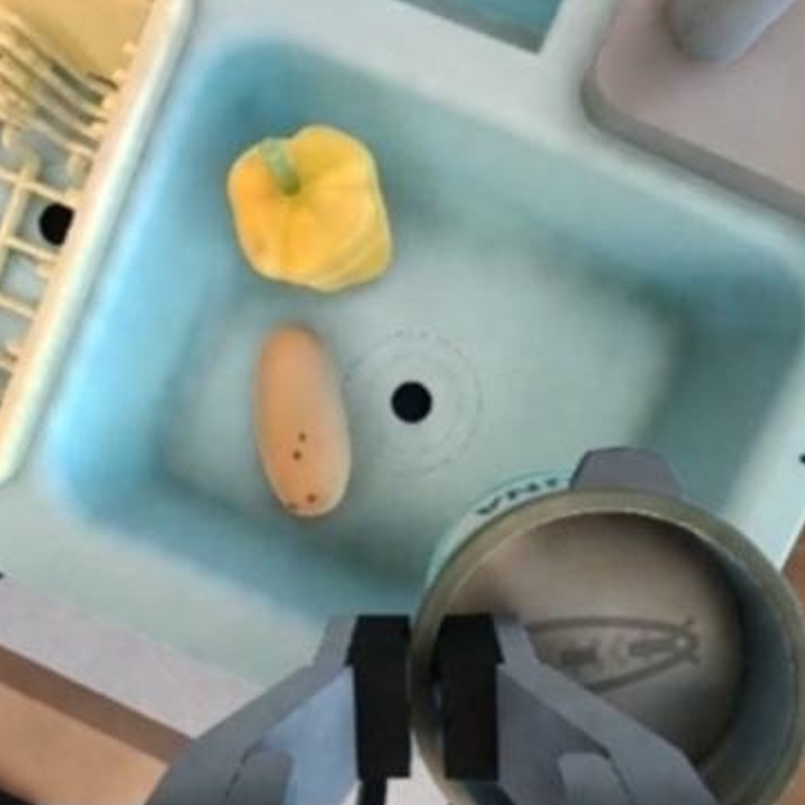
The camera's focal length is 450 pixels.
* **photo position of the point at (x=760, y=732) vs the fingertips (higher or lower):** Lower
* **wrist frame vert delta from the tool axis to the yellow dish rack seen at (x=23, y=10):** Up by 18 cm
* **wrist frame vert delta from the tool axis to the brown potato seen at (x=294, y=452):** Up by 2 cm
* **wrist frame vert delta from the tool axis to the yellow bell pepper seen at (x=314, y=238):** Up by 9 cm
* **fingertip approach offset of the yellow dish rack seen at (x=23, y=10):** 7 cm
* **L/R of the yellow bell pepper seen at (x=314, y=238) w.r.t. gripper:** Left
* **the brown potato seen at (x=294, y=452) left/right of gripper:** Left
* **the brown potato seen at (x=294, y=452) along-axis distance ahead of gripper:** 8 cm
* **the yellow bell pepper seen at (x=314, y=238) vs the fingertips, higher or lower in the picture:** Higher
